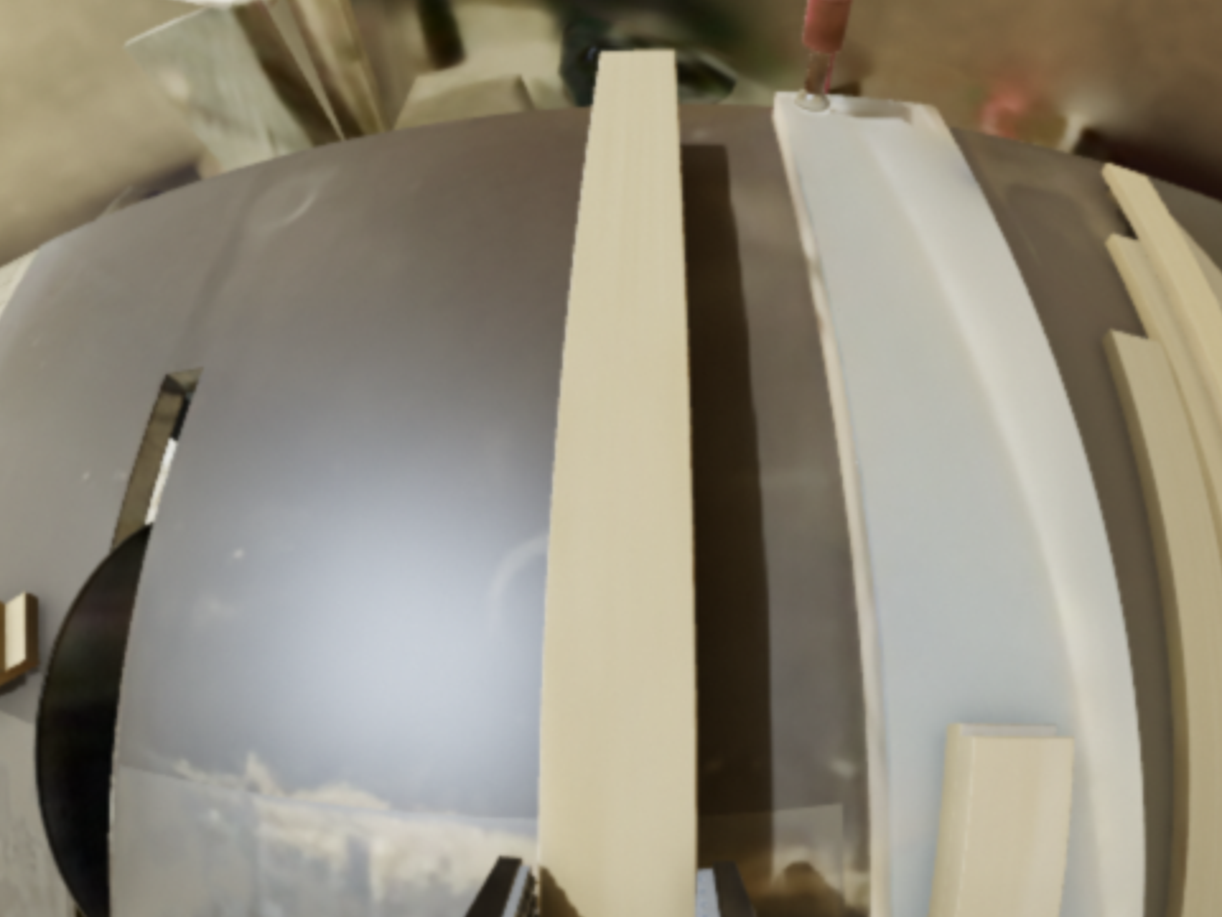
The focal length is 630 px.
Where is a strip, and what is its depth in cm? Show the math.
Position in the image: (607, 755)
Endpoints: (542, 666), (694, 666)
Size in the image = 694 - 542 = 152 px
Real size ≈ 3.3 cm
Depth = focal length × real size / size in the image = 630 × 3.3 / 152 = 13.7 cm
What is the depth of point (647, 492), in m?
0.147
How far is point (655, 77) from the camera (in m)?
0.217
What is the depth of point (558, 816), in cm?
12.1
